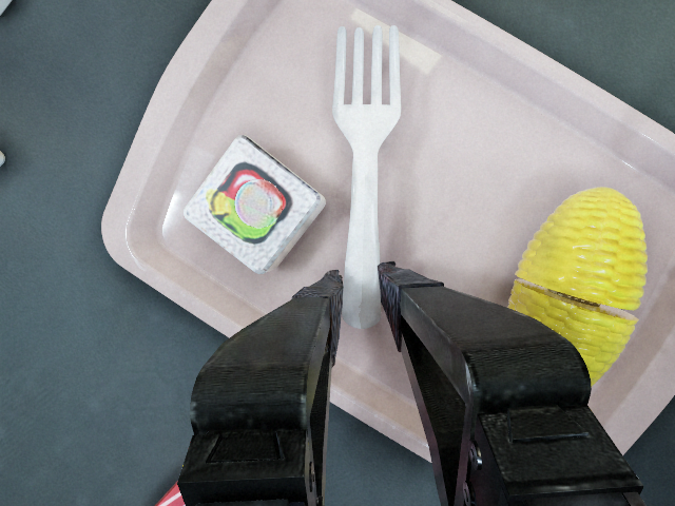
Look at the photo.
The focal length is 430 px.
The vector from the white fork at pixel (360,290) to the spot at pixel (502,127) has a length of eighty-six millimetres.
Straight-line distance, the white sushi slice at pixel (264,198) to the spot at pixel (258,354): eighty millimetres.
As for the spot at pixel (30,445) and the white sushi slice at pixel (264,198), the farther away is the spot at pixel (30,445).
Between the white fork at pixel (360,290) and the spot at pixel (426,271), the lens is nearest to the white fork at pixel (360,290).
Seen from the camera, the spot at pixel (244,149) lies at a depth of one hundred fifty-one millimetres.
